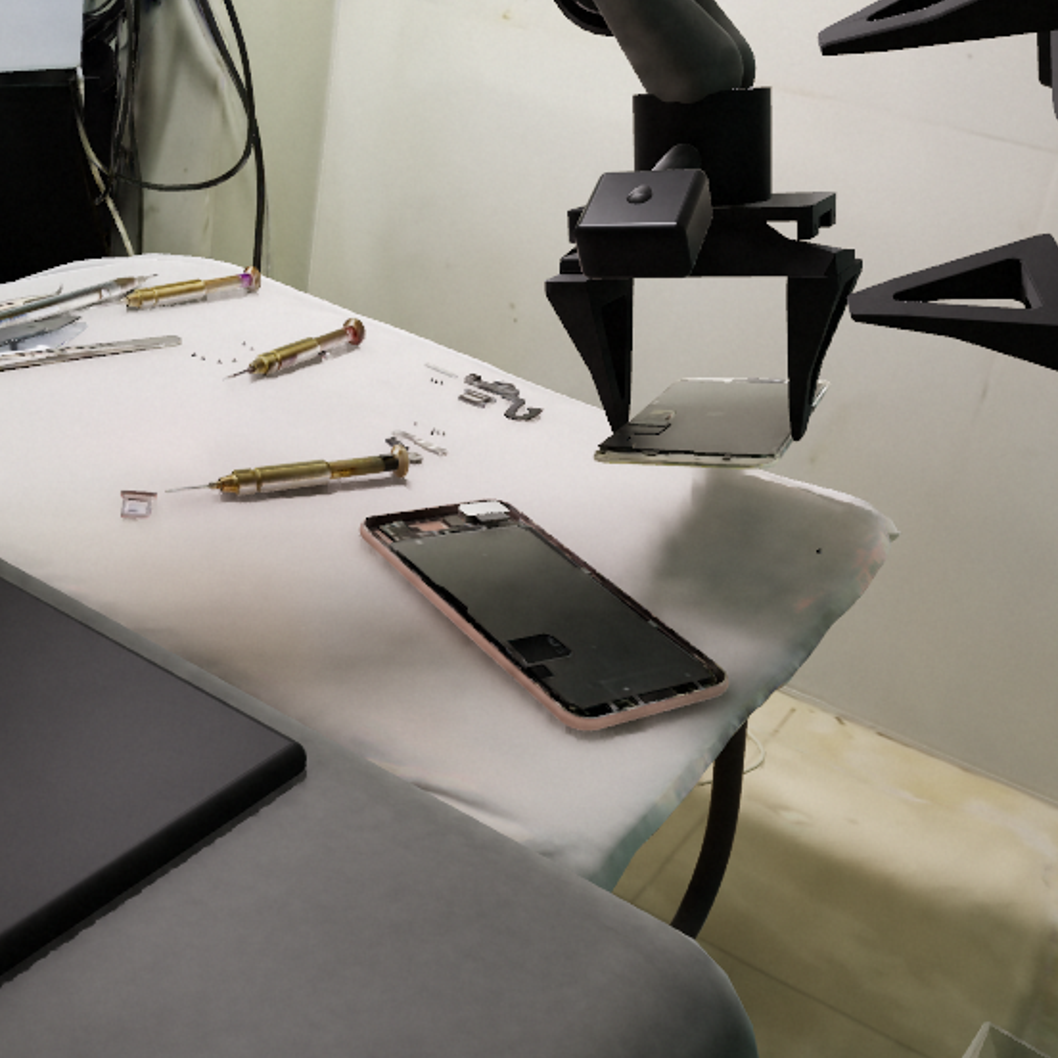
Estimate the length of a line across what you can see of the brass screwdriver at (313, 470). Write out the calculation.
Actual size ≈ 9.3 cm
Edge pixels: (211, 482), (408, 459)
Size in the image = √((408 - 211)² + (482 - 459)²) = 198 px
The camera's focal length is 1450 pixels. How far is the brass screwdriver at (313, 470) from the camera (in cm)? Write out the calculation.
Distance = focal length · actual size / size in the image = 1450 · 9.3 / 198 = 68.1 cm
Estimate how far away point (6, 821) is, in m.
0.335
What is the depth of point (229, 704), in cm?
39.2
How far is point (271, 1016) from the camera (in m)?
0.305
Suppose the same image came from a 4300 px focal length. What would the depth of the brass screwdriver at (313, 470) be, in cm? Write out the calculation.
Distance = focal length · actual size / size in the image = 4300 · 9.3 / 198 = 202.0 cm
